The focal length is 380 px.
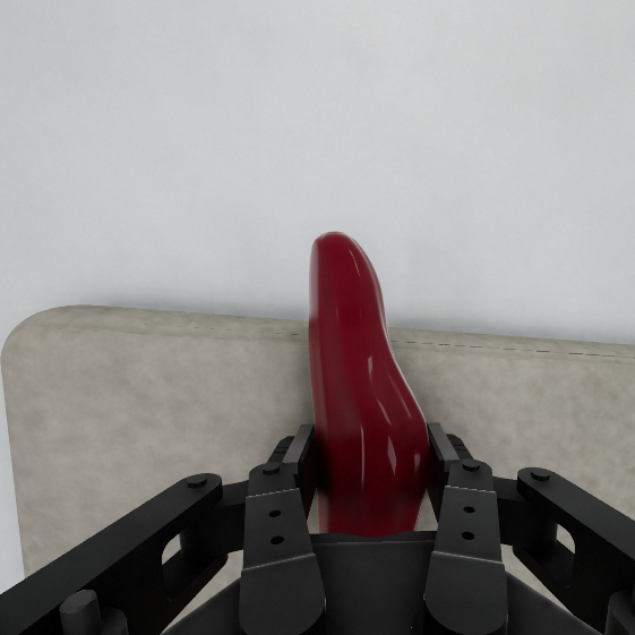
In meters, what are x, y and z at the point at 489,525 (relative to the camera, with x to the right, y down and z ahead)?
(0.035, 0.043, 0.065)

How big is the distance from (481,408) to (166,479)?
0.443 feet

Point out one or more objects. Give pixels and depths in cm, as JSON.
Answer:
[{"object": "red pepper", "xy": [365, 370], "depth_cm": 12.2}]

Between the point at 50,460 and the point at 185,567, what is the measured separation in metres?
0.10

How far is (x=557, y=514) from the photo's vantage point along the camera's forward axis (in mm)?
76

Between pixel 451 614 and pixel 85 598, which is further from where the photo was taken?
pixel 85 598

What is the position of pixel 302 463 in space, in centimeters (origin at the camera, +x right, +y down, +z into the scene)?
(-0.2, 4.8, 11.4)

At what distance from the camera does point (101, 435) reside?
165 mm

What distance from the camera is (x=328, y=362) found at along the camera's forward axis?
0.13 metres

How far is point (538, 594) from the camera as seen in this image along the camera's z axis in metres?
0.05

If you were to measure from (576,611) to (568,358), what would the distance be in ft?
0.36

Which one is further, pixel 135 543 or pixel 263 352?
pixel 263 352

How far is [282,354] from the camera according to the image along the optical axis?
16.0 centimetres

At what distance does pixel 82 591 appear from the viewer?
2.71 inches

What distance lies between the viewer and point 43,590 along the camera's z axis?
0.07 meters

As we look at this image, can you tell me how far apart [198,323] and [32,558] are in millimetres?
124

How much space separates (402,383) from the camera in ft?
0.41
